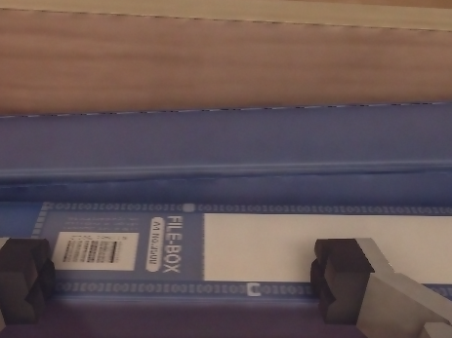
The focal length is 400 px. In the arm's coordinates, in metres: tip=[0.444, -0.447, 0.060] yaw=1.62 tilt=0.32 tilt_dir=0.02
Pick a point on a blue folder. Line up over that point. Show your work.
Blue folder: at (426, 166)
Spot straight below the gripper: (185, 188)
Error right in the picture ≈ 0.079 m
Error up in the picture ≈ 0.009 m
Picture right, in the arm's axes = (cos(yaw), sin(yaw)) = (cos(1.62), sin(1.62)) = (-0.049, 0.999)
Picture up, in the arm's axes = (-sin(yaw), cos(yaw)) = (-0.999, -0.049)
Move = error right × picture right + error up × picture up = 0.079 × (-0.049, 0.999) + 0.009 × (-0.999, -0.049) = (-0.013, 0.078) m
Goal = tip + move = (0.444, -0.447) + (-0.013, 0.078) = (0.431, -0.369) m
Length of the move = √((-0.013)² + 0.078²) = 0.079 m
Already lined up (within 0.02 m)? 0.079 ≥ 0.02, so no
